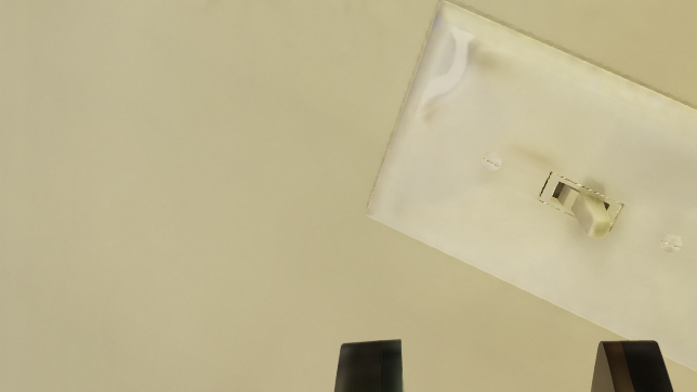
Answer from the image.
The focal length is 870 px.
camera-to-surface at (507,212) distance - 10.8 inches
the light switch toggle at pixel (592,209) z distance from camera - 10.1 inches
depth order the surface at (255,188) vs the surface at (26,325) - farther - The surface at (26,325)
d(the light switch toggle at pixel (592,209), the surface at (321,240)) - 4.0 inches
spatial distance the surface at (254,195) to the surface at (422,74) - 3.3 inches
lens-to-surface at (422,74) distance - 10.5 inches
